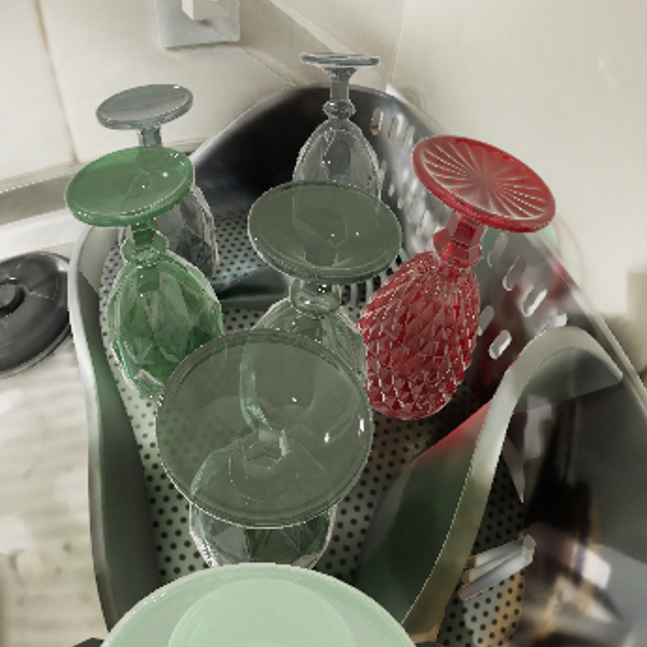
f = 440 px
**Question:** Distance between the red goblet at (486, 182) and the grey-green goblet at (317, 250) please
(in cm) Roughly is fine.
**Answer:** 9 centimeters.

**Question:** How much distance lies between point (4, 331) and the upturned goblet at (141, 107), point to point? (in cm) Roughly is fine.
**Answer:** 21 centimeters.

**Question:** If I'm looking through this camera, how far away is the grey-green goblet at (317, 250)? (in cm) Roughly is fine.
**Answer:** 17 centimeters.

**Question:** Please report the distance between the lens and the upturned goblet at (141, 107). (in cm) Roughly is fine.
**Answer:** 24 centimeters.

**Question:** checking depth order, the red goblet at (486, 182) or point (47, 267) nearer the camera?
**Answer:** The red goblet at (486, 182).

